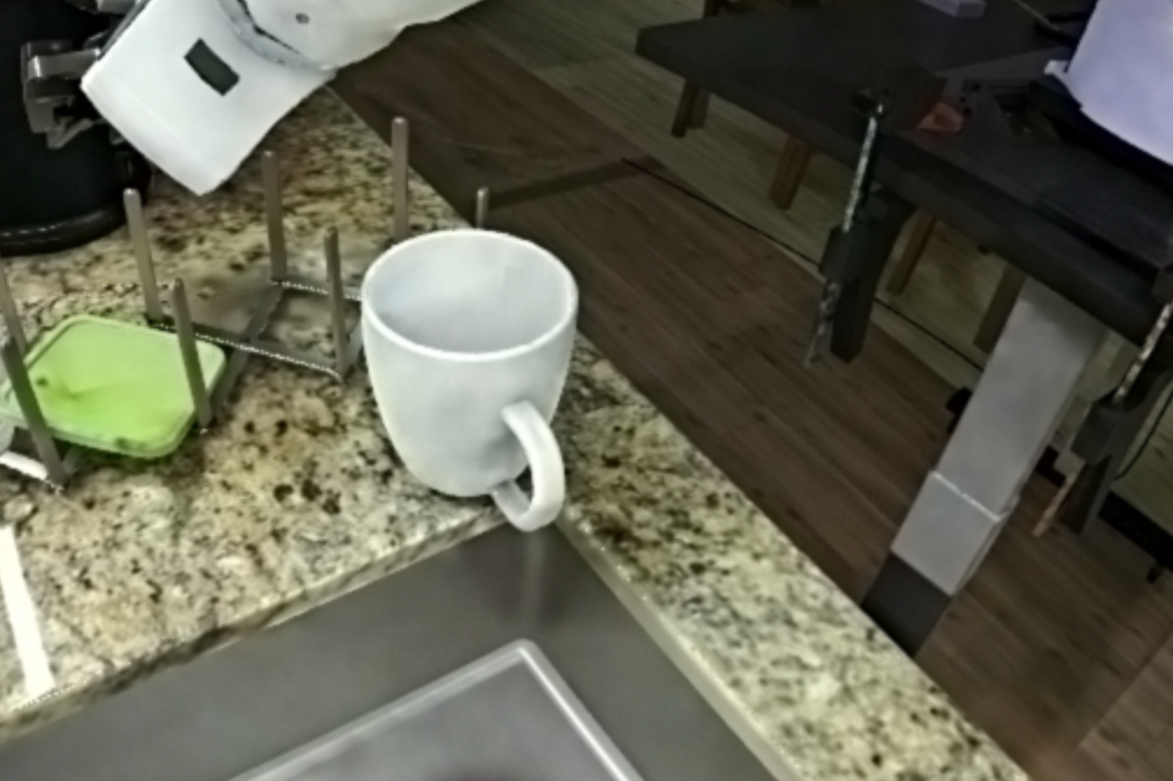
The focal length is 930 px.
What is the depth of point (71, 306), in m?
0.508
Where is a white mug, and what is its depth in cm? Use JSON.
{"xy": [425, 318], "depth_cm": 44.2}
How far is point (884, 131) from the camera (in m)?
0.525
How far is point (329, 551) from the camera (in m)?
0.414
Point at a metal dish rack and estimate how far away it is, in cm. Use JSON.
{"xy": [134, 206], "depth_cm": 44.2}
